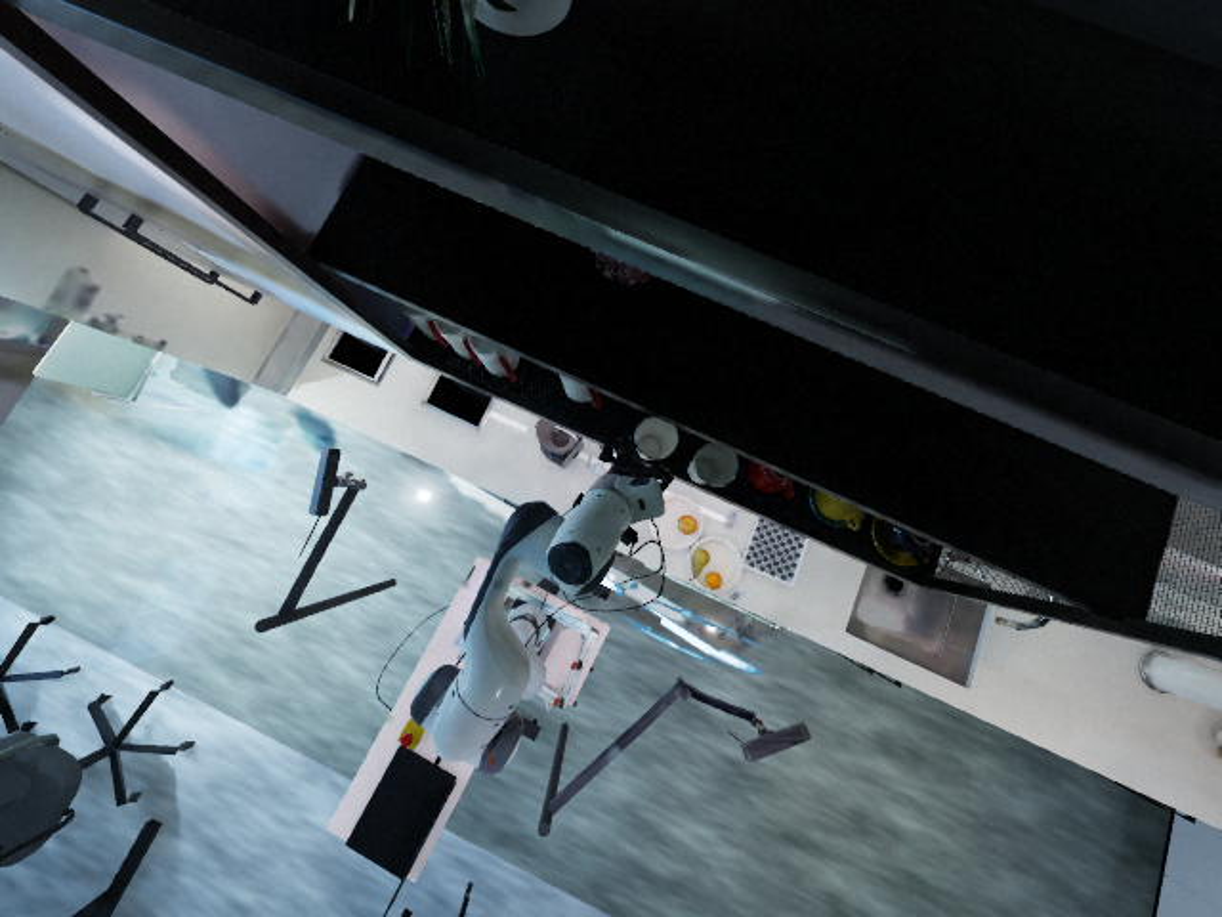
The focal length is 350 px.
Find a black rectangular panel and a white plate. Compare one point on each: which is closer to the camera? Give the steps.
Black rectangular panel: at (409, 778), depth ≈ 126.7 cm
White plate: at (718, 549), depth ≈ 142.6 cm
Depths: 126.7 < 142.6
Answer: black rectangular panel
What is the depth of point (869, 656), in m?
1.371
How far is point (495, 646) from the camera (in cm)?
55.7
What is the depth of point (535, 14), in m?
0.220
